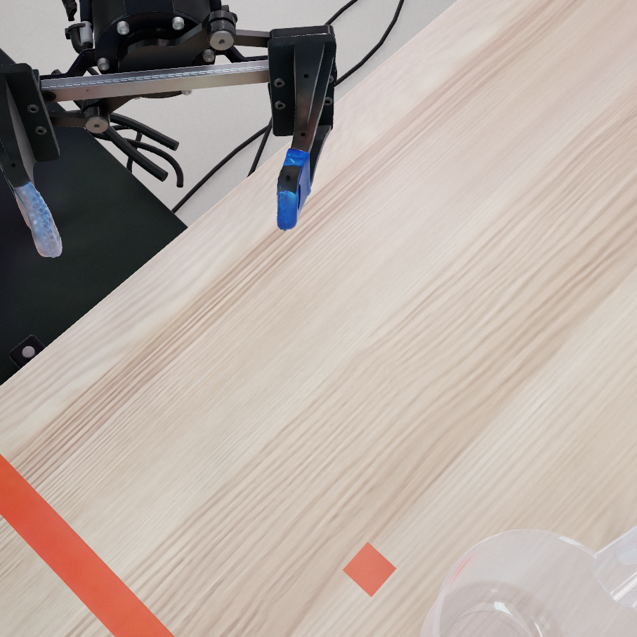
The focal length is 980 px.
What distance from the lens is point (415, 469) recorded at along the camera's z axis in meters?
0.524

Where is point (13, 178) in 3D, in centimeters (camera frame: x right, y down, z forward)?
(-12.8, -5.8, 40.8)

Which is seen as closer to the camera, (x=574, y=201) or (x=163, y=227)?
(x=574, y=201)

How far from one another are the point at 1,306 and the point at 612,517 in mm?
497

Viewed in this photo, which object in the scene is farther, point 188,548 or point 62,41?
point 62,41

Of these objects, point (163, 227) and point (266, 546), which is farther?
point (163, 227)

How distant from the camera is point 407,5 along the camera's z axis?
1.567m

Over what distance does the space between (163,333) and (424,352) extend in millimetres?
147

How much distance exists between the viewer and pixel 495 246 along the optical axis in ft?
1.912

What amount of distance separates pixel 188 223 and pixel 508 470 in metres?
0.921

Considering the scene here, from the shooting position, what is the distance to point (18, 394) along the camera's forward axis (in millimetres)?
521

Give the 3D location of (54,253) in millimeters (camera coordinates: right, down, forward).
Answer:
(-111, -27, 409)

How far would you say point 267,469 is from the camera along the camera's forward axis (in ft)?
1.695

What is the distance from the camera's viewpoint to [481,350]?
1.821 feet

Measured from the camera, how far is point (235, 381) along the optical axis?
53.5cm

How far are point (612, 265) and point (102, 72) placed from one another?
314 millimetres

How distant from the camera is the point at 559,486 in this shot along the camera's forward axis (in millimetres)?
528

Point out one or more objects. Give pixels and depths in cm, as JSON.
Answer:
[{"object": "empty clear measuring cup", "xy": [496, 635], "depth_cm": 49.2}]
